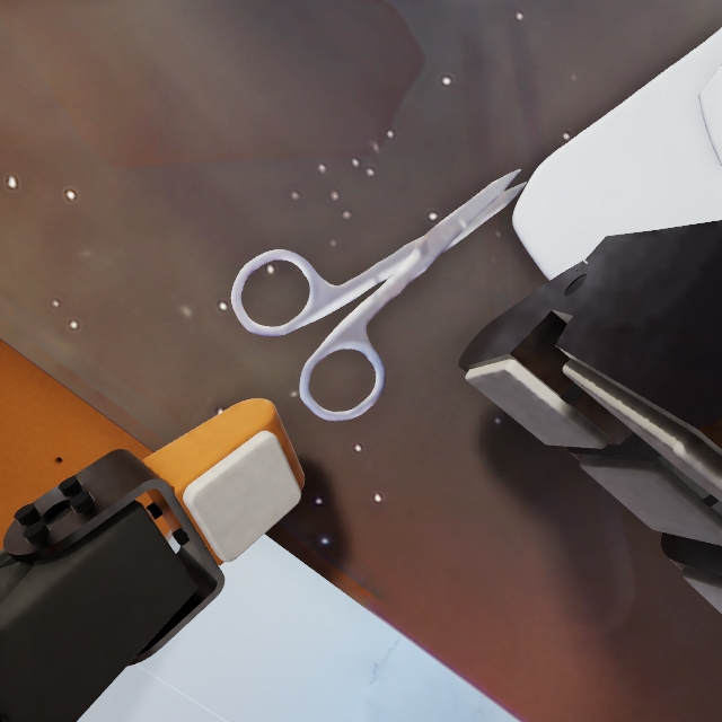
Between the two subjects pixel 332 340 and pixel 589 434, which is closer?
pixel 589 434

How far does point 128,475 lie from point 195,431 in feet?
0.07

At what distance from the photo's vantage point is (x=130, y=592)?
0.10m

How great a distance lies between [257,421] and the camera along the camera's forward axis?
11.5 cm

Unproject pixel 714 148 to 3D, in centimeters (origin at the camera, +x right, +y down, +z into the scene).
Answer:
(10.8, -6.5, 15.0)

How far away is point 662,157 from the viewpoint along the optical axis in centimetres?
15.0

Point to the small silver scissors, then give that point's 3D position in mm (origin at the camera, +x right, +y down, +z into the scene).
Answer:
[414, 263], at (16, -30, 150)

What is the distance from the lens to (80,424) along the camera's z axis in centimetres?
73.7

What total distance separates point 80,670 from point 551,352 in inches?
4.17

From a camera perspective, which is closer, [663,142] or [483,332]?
[483,332]

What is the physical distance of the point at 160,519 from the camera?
0.76 m

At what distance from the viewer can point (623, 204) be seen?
0.15 meters

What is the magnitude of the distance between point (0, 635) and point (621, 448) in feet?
0.40

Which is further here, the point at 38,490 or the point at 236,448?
the point at 38,490

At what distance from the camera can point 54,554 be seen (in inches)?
3.56

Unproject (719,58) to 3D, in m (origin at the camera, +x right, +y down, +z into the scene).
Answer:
(0.107, -0.091, 0.147)

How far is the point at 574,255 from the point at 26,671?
0.16 metres

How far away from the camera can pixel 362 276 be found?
0.492 feet
